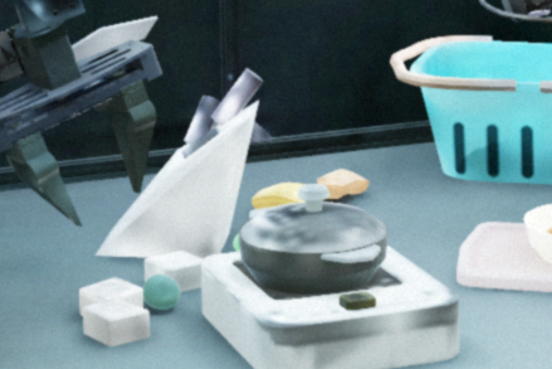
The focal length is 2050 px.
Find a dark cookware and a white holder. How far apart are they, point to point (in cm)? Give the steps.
Dark cookware: at (274, 227), depth ≈ 157.1 cm
White holder: at (193, 203), depth ≈ 177.9 cm
Gap across the image ≈ 7.3 cm
Depth gap = 177.9 - 157.1 = 20.8 cm
Straight-line distance = sqrt(gap across the image^2 + depth gap^2) = sqrt(7.3^2 + 20.8^2) = 22.0 cm
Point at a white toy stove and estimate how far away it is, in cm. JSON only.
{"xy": [420, 304], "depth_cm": 153.3}
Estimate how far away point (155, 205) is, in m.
1.786
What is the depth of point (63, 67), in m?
1.548
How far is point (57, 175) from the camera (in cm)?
155.1
